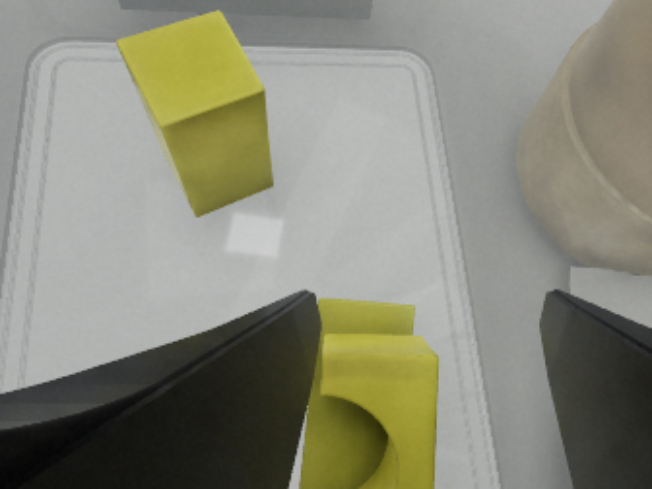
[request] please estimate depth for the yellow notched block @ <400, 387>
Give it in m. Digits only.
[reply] 0.142
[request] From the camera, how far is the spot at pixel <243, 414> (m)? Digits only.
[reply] 0.078
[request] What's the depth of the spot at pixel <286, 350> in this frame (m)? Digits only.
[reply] 0.096
